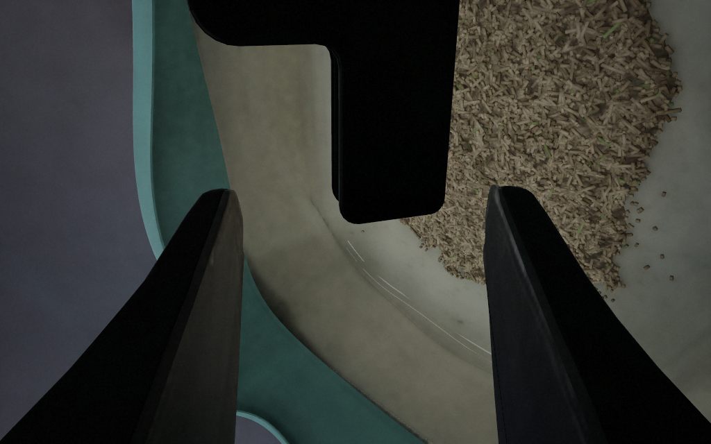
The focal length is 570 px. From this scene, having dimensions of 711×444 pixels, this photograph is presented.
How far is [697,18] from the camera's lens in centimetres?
22.4

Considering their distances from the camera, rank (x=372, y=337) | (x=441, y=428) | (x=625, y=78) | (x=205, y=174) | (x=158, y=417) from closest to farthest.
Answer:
(x=158, y=417) < (x=625, y=78) < (x=205, y=174) < (x=441, y=428) < (x=372, y=337)

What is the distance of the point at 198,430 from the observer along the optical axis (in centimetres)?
8.1

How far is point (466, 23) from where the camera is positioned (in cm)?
28.2

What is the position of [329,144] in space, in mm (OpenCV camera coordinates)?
(-19, -58, 422)

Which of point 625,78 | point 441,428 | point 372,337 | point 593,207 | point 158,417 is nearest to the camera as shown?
point 158,417

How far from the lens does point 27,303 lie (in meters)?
0.41

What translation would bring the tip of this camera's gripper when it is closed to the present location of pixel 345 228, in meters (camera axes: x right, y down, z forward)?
(-0.009, -0.001, 0.372)

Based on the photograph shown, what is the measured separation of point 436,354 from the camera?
46.7 centimetres

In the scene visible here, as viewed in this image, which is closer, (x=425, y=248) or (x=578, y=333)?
(x=578, y=333)

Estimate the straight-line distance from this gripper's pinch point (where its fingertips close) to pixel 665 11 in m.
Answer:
0.19

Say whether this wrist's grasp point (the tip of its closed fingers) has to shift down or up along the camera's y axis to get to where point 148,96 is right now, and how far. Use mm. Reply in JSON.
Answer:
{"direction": "up", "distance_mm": 62}

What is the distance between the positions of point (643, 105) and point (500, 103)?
0.07 metres

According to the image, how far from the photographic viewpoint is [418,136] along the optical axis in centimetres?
10.4

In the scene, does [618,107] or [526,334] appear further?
[618,107]

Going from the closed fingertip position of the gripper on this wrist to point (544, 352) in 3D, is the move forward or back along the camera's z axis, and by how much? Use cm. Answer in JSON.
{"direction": "back", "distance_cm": 3.6}

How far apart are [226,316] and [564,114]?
231 mm

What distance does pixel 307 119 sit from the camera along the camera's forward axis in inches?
15.69

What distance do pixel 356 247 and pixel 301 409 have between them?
0.14 metres

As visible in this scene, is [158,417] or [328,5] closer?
[158,417]

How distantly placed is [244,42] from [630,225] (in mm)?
272

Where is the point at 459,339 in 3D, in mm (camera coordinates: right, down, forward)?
(86, 97, 469)

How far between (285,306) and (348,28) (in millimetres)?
407

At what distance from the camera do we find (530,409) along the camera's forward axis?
8.3 cm

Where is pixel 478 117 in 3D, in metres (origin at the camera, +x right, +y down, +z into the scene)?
(0.066, -0.056, 0.302)

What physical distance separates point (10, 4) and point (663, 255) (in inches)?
18.76

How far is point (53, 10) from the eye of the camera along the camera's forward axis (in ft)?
1.45
